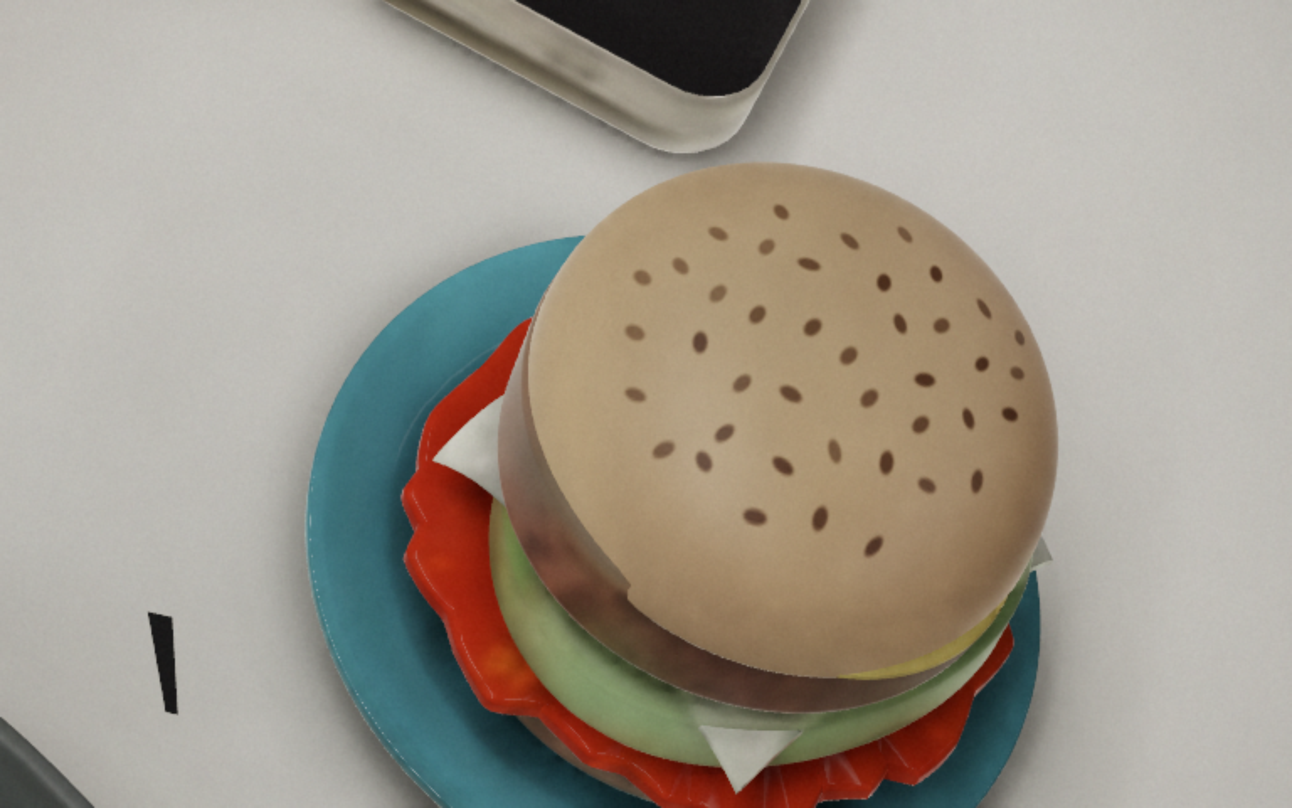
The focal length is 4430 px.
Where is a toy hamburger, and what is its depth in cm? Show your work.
Location: (732, 613)
Opposite edges: (582, 770), (911, 203)
Size in the image = sqrt((911 - 582)**2 + (770 - 203)**2) = 656 px
Physical size ~ 8.0 cm
Distance = focal length * physical size / size in the image = 4430 * 8.0 / 656 = 54.0 cm
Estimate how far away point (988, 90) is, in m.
0.64
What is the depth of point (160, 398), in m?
0.57
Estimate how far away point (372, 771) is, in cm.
55.6
